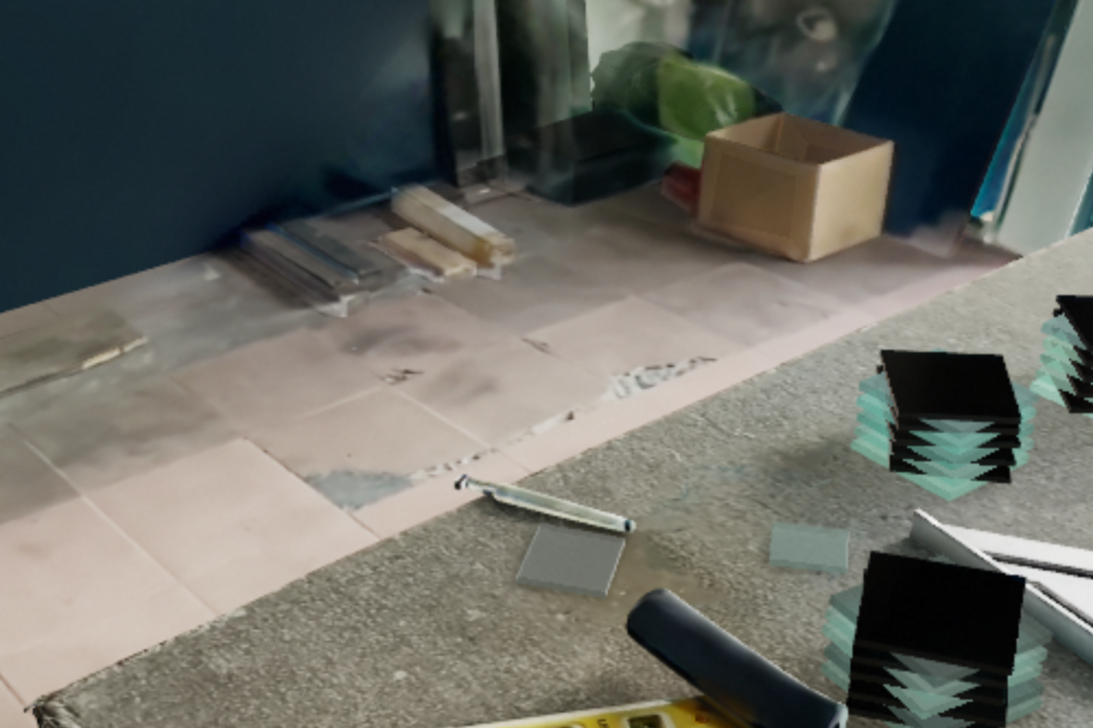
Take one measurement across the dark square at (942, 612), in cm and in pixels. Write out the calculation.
True span ≈ 9.1 cm
Endpoints: (861, 599), (1020, 626)
Span in pixels = √((1020 − 861)² + (626 − 599)²) = 161 px
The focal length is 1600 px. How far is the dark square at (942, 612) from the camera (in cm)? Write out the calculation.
Depth = focal length × true span / span in pixels = 1600 × 9.1 / 161 = 90.4 cm
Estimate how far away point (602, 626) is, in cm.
103.2
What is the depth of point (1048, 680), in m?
0.99
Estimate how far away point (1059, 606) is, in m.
1.02
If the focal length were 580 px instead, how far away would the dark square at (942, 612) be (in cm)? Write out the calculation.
Depth = focal length × true span / span in pixels = 580 × 9.1 / 161 = 32.8 cm
